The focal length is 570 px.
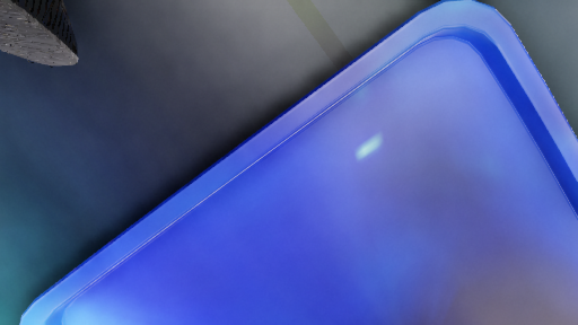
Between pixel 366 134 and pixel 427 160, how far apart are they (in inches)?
1.18

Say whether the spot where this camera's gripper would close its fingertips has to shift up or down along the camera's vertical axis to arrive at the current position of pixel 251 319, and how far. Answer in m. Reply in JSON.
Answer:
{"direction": "down", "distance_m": 0.059}

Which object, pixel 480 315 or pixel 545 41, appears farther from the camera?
pixel 480 315

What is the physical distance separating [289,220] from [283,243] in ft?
0.038

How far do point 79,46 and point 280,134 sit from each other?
87 mm

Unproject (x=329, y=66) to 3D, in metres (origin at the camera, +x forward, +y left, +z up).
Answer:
(0.232, -0.016, 0.039)

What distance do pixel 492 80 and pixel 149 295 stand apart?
0.589ft

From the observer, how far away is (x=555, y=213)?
0.851ft

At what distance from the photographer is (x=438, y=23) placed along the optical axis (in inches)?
8.42

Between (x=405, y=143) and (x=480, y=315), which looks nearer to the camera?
(x=405, y=143)

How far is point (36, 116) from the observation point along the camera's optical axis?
0.234 metres

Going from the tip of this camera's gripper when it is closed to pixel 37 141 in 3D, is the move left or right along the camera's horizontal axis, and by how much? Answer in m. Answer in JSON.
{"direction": "left", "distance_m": 0.037}

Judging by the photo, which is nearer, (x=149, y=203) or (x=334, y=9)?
(x=334, y=9)

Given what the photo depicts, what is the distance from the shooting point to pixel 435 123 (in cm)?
24.1

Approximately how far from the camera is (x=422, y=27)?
0.702 ft

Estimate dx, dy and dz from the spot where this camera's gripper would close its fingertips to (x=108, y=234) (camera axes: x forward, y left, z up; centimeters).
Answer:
(5.7, 1.3, -1.6)

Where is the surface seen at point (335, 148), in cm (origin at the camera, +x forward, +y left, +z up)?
(24.3, -2.0, 0.6)

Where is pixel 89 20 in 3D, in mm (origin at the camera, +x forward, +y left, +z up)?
(221, 77, 55)

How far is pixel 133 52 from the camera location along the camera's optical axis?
0.226 metres

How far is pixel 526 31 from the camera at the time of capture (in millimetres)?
231

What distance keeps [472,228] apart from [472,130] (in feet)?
0.156

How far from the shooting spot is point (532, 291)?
27.4 centimetres

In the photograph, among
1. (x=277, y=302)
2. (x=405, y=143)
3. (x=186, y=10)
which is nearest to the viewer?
(x=186, y=10)

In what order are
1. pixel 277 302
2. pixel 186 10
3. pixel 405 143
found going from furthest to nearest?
pixel 277 302, pixel 405 143, pixel 186 10

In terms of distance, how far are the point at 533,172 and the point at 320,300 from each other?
11.3cm

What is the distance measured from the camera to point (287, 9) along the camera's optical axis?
223 mm

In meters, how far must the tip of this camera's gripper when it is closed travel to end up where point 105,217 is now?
0.056
